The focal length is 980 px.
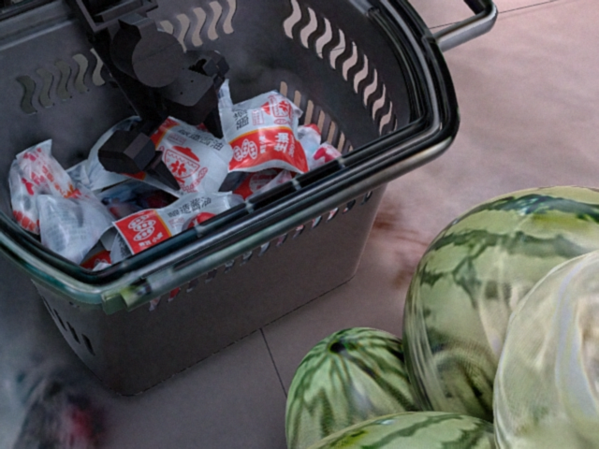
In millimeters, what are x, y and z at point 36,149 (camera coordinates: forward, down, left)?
(1137, -87, 305)

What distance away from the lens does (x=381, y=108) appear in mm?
1124

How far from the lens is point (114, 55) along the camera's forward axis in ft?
3.317

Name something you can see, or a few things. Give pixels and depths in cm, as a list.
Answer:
- pouch [21, 188]: 111.4 cm
- black plastic basket [151, 354]: 109.7 cm

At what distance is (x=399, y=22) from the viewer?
1.072 m

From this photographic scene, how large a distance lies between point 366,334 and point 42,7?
49.4 cm

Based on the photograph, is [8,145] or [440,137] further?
[8,145]

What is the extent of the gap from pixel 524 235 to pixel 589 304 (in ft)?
0.485

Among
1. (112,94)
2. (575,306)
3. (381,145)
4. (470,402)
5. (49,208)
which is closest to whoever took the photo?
(575,306)

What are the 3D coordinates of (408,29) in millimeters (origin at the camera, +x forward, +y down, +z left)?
(1066, -212, -118)

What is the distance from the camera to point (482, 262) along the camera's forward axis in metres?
0.792

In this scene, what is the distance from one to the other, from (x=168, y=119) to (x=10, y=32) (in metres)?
0.238

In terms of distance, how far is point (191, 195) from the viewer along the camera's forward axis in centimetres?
114.8

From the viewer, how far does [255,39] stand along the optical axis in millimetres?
1243

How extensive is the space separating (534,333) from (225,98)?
0.663m

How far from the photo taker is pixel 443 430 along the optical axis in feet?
2.386

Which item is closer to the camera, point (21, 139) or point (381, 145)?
point (381, 145)

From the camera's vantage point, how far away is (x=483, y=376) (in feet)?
2.543
